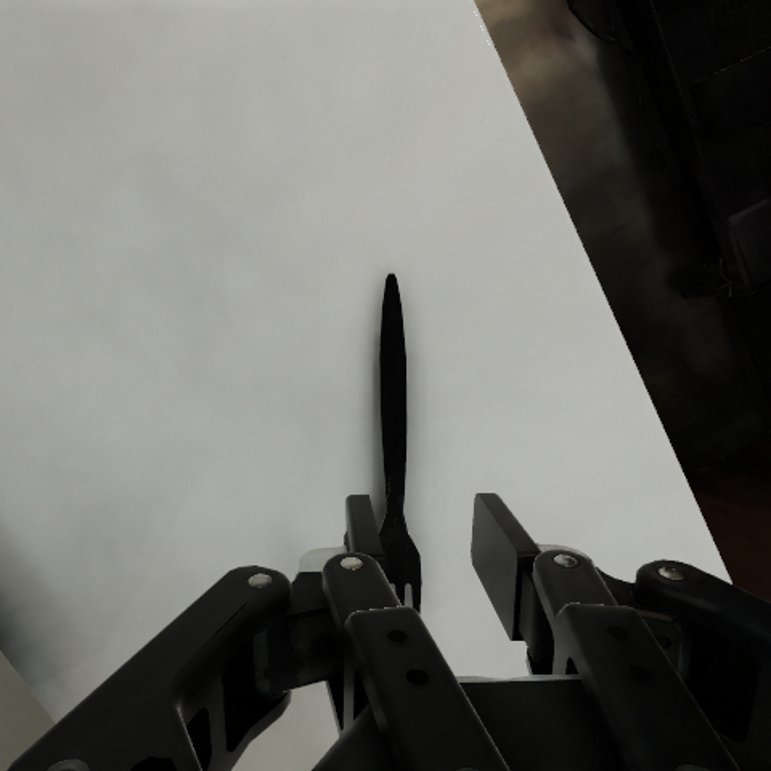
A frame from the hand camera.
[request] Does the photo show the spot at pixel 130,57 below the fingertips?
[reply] No.
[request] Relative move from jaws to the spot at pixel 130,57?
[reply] The spot at pixel 130,57 is 0.090 meters to the left, 0.141 meters up and 0.063 meters forward.
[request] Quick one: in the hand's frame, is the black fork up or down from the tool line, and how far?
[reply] Around 0.004 meters up, I think.
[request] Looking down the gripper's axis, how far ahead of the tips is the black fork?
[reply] The black fork: 0.050 meters.
